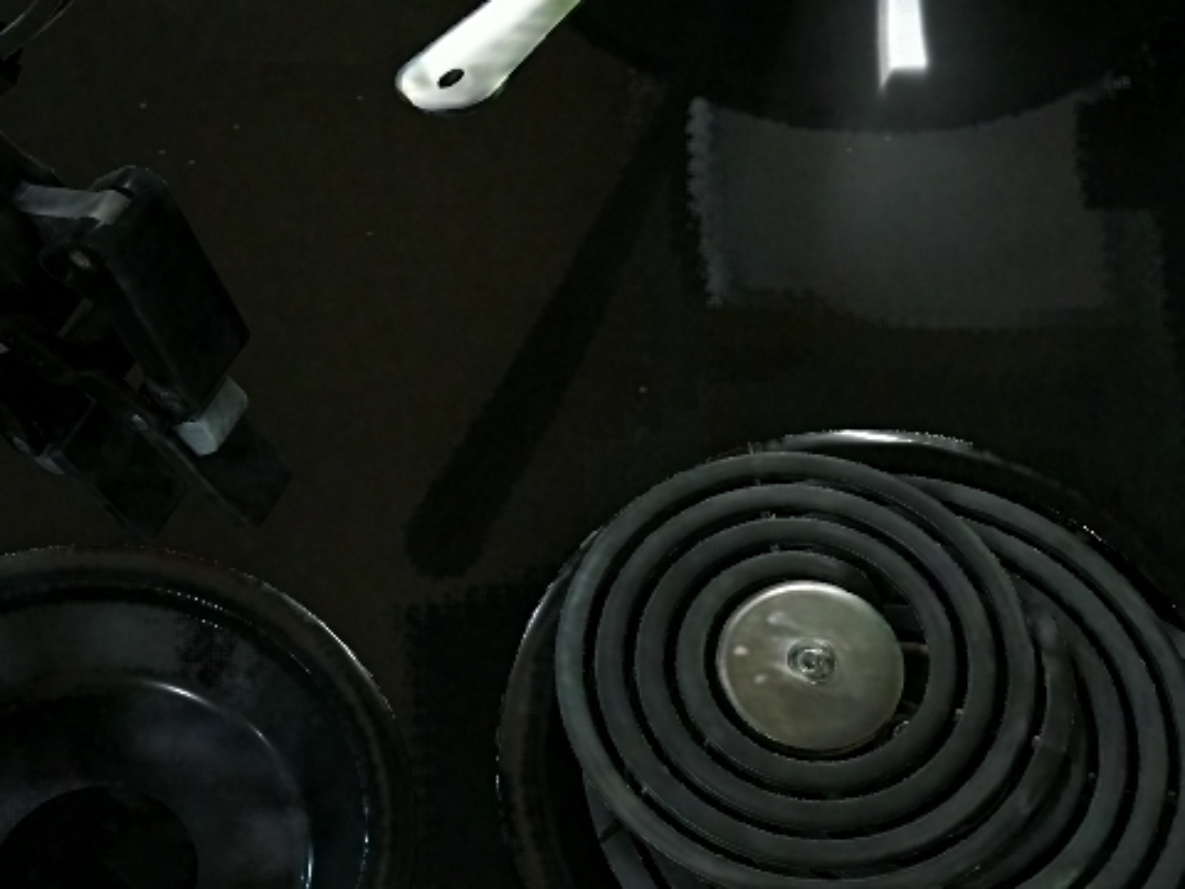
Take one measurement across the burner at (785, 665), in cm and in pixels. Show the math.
Actual size: about 14.8 cm
Opposite edges: (556, 665), (1070, 665)
Size in the image = 1070 - 556 = 514 px
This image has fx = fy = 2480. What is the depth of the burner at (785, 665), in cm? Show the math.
Distance from the camera = focal length * actual size / size in the image = 2480 * 14.8 / 514 = 71.4 cm
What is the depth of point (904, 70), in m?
0.878
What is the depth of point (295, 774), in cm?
71.6
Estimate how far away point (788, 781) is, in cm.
68.3
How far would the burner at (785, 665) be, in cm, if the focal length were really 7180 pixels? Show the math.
Distance from the camera = focal length * actual size / size in the image = 7180 * 14.8 / 514 = 206.7 cm
